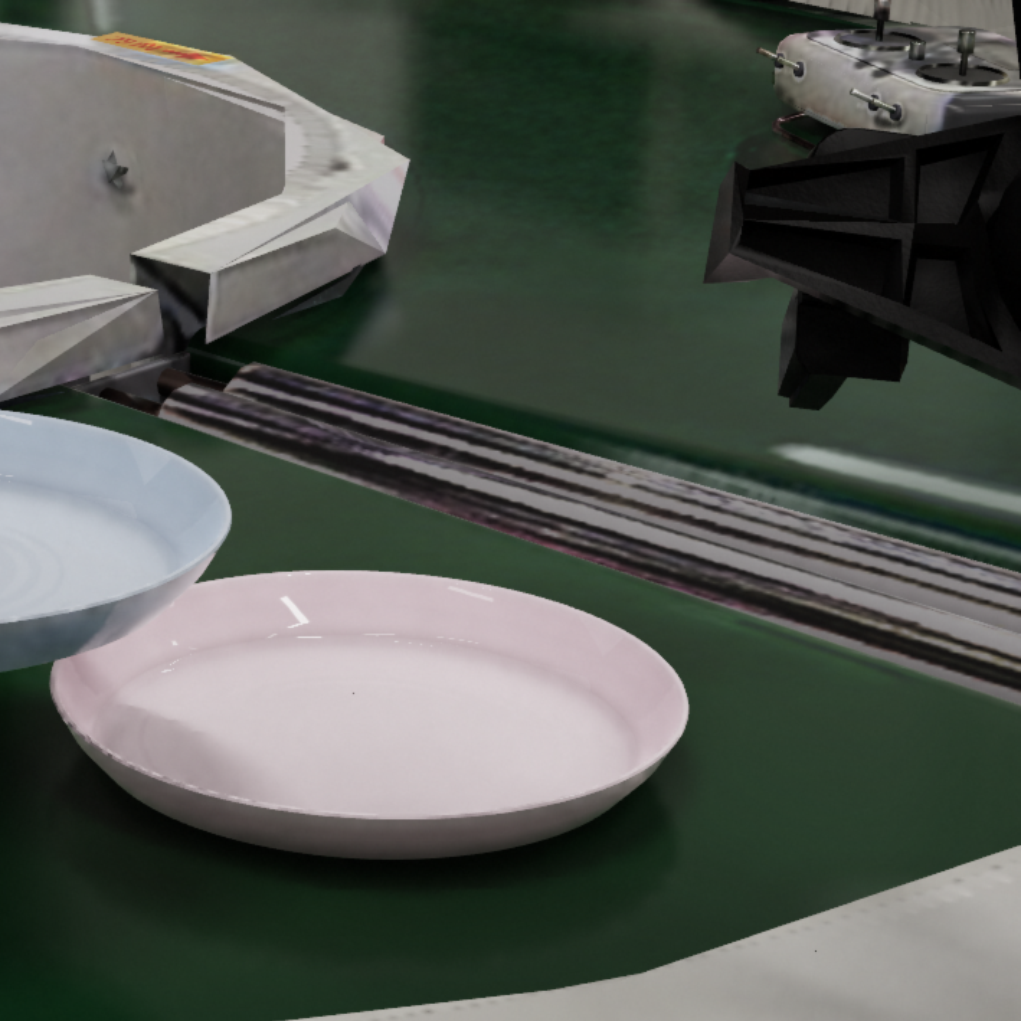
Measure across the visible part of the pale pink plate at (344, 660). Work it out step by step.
Real size ~ 17.6 cm
Edges: (60, 714), (688, 714)
Size in the image = 688 - 60 = 628 px
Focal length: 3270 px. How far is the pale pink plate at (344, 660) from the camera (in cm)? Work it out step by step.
Distance = focal length * real size / size in the image = 3270 * 17.6 / 628 = 91.6 cm
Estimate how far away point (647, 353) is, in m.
1.312
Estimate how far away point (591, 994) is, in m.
0.718
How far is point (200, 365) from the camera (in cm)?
131.6
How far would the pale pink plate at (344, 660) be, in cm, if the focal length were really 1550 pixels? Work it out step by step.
Distance = focal length * real size / size in the image = 1550 * 17.6 / 628 = 43.4 cm
